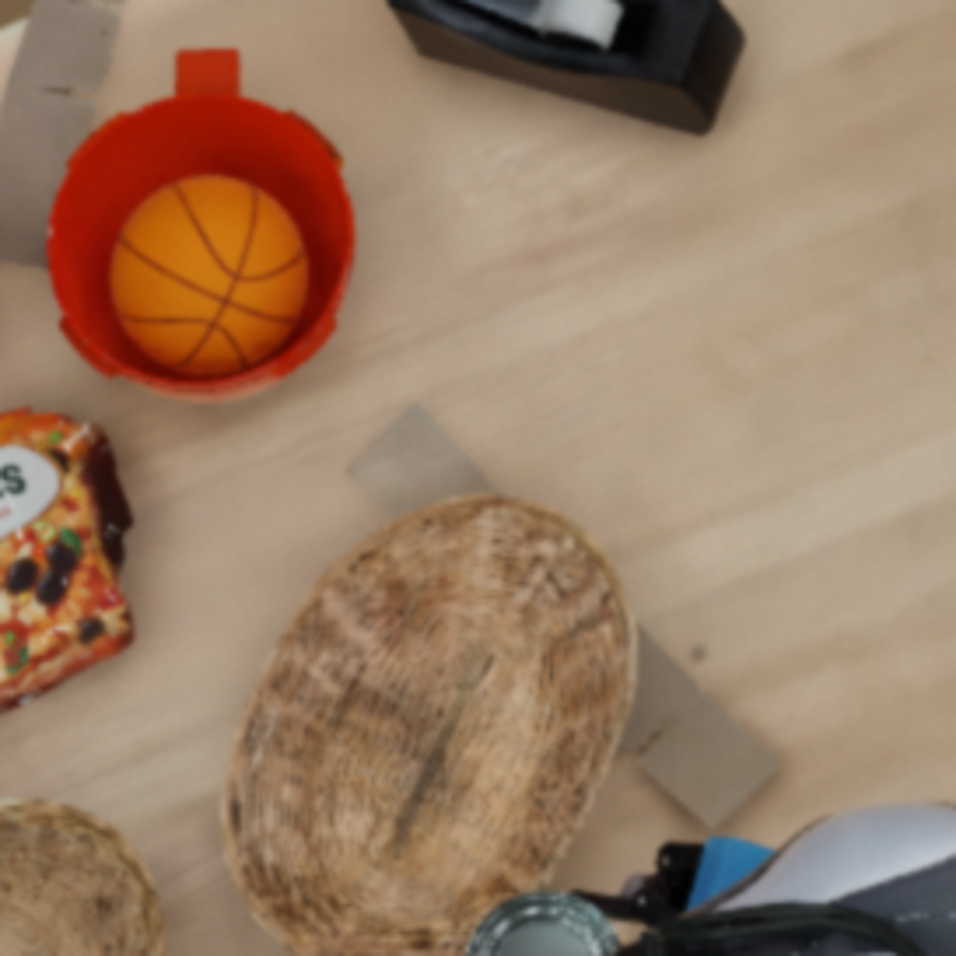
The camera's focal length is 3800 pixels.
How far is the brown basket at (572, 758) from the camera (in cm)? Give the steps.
Actual span ≈ 15.6 cm
Edges: (270, 655), (588, 814)
Apparent span = √((588 - 270)² + (814 - 655)²) = 356 px
Depth = focal length · actual span / apparent span = 3800 · 15.6 / 356 = 166.5 cm
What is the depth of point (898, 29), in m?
1.736
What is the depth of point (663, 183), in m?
1.746
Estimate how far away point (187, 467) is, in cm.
176.9
